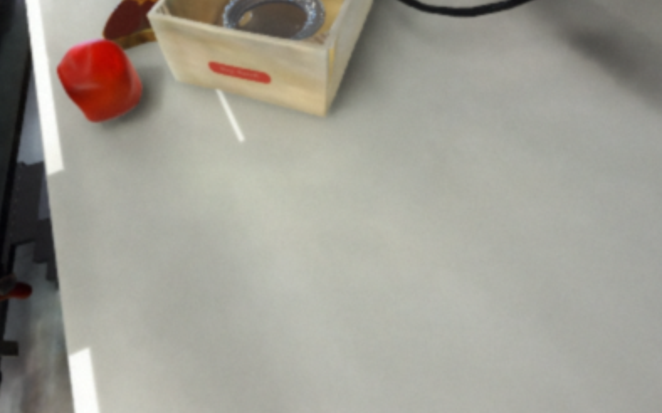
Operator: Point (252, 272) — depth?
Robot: 22.6 cm.
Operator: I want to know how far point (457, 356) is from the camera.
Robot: 21.6 cm.
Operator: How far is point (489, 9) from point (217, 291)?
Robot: 25.6 cm.
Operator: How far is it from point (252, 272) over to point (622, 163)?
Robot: 23.8 cm.
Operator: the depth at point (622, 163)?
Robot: 26.7 cm.
